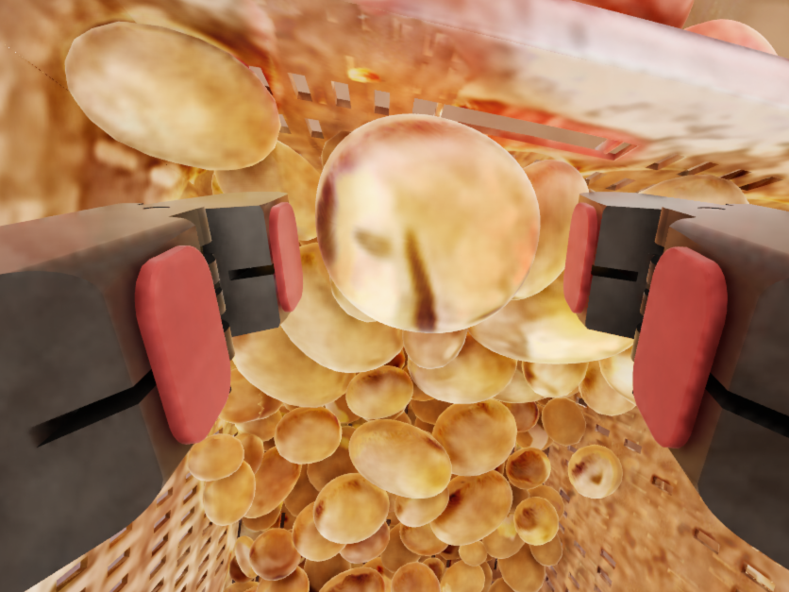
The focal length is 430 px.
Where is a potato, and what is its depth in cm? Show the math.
Position in the image: (427, 238)
Edges: (315, 202), (536, 246)
Size in the image = √((536 - 315)² + (246 - 202)²) = 225 px
Actual size ≈ 8.0 cm
Depth = focal length · actual size / size in the image = 430 · 8.0 / 225 = 15.3 cm
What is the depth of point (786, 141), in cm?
15.9
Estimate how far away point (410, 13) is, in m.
0.12
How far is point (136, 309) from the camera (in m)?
0.07
